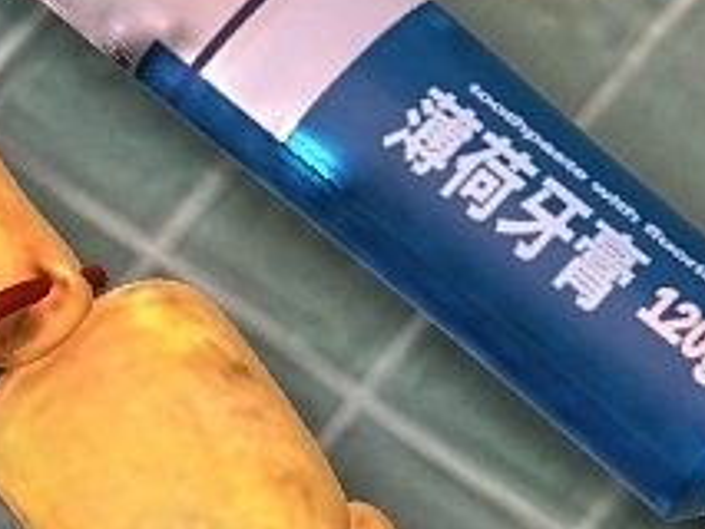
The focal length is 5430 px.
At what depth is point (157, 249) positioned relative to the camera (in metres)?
0.844

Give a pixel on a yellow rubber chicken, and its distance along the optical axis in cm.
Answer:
(97,454), 80.1 cm

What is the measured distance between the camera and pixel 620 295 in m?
0.815

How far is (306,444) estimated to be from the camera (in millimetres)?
811

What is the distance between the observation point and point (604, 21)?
864mm

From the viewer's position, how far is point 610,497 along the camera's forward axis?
836 mm

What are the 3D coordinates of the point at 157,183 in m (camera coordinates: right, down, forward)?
(-0.030, -0.013, 0.848)

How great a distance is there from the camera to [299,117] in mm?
830

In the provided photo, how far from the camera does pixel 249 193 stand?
2.785 feet

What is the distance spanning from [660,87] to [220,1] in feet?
0.244

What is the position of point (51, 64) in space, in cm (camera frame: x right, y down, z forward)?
(-4.7, -3.1, 85.3)

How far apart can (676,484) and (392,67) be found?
7.8 centimetres

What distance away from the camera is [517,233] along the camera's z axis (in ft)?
2.688

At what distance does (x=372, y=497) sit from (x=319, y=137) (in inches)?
2.20

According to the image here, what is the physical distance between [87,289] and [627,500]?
91mm
